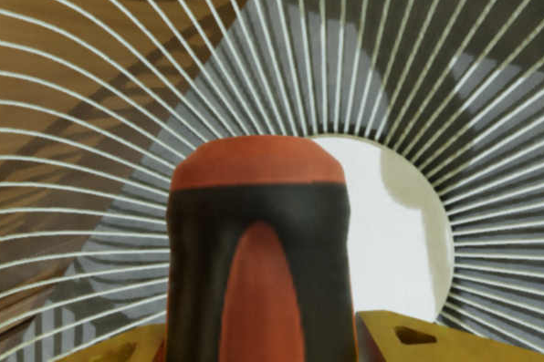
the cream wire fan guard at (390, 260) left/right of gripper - Right.
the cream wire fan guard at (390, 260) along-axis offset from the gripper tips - 5.8 centimeters.
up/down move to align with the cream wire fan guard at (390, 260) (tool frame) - Down by 3.1 centimeters.
